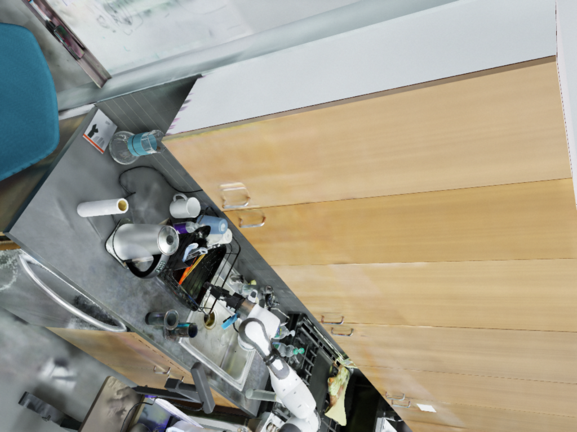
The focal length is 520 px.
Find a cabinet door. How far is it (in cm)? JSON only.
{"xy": [523, 228], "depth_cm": 141.9}
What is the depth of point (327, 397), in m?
3.26
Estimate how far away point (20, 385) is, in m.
2.52
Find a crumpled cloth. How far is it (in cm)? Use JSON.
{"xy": [338, 386], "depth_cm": 323.2}
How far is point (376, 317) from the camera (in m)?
2.11
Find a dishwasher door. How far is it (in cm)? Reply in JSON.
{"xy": [32, 288], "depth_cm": 199.7}
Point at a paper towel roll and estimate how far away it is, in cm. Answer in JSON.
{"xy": [87, 211], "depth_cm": 184.2}
